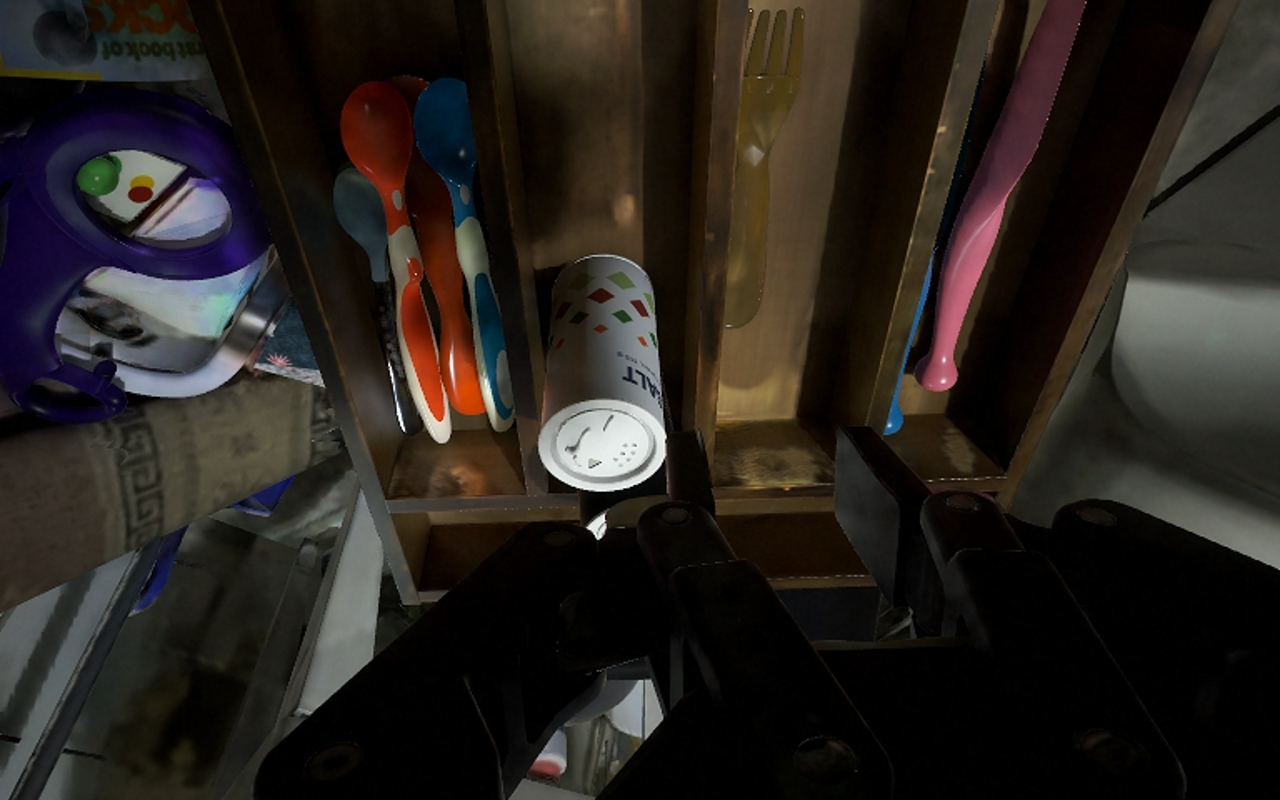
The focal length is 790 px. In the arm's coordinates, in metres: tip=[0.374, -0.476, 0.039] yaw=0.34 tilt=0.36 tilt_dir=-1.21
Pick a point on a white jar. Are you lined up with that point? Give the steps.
White jar: at (612, 364)
Going straight down, the gripper lands at: (709, 228)
Offset right in the image ≈ -0.033 m
Offset up in the image ≈ -0.034 m
Image right, in the arm's axes = (cos(yaw), sin(yaw)) = (cos(0.34), sin(0.34)) = (0.943, 0.333)
Image up, in the arm's axes = (-sin(yaw), cos(yaw)) = (-0.333, 0.943)
Move = offset right × image right + offset up × image up = -0.033 × (0.943, 0.333) + (-0.034) × (-0.333, 0.943) = (-0.020, -0.043) m
Target = tip + move = (0.374, -0.476) + (-0.020, -0.043) = (0.354, -0.519) m
Length of the move = √((-0.020)² + (-0.043)²) = 0.047 m
Lined up (within 0.02 m)? 0.047 ≥ 0.02, so no
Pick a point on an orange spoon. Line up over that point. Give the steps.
Orange spoon: at (365, 129)
Going straight down, the gripper lands at: (709, 228)
Offset right in the image ≈ -0.107 m
Offset up in the image ≈ 0.030 m
Image right, in the arm's axes = (cos(yaw), sin(yaw)) = (cos(0.34), sin(0.34)) = (0.943, 0.333)
Image up, in the arm's axes = (-sin(yaw), cos(yaw)) = (-0.333, 0.943)
Move = offset right × image right + offset up × image up = -0.107 × (0.943, 0.333) + 0.030 × (-0.333, 0.943) = (-0.111, -0.007) m
Target = tip + move = (0.374, -0.476) + (-0.111, -0.007) = (0.263, -0.483) m
Length of the move = √((-0.111)² + (-0.007)²) = 0.111 m
Already lined up (within 0.02 m)? 0.111 ≥ 0.02, so no
